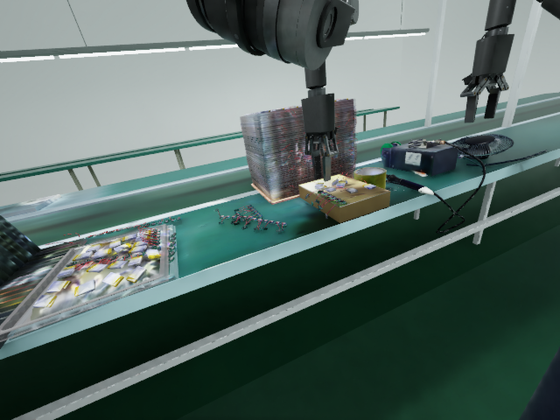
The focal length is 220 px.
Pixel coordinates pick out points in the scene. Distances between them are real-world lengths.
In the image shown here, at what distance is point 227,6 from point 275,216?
1.445ft

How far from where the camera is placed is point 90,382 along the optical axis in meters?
1.007

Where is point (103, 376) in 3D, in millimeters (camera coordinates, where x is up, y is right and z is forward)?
(-772, -817, 1024)

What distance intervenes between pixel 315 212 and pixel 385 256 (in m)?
1.159

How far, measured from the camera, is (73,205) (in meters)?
0.989

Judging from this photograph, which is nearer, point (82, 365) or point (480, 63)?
point (480, 63)

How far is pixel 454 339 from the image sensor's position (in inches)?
37.59

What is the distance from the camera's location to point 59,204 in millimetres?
1044

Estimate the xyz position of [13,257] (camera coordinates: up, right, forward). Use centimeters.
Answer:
(-10.8, -60.3, 50.0)

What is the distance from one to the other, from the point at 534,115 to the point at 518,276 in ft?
3.438

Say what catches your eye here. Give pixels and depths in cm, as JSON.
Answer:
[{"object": "dark soldering station", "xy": [441, 159], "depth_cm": 67.1}]

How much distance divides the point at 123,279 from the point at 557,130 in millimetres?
1677

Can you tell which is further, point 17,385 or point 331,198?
point 17,385

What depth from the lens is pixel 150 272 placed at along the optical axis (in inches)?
16.23

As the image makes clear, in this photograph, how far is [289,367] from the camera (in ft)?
3.096

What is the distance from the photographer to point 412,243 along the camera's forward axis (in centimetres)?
158.9

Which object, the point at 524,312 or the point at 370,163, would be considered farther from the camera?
the point at 524,312

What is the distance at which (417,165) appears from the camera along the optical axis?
0.712 metres
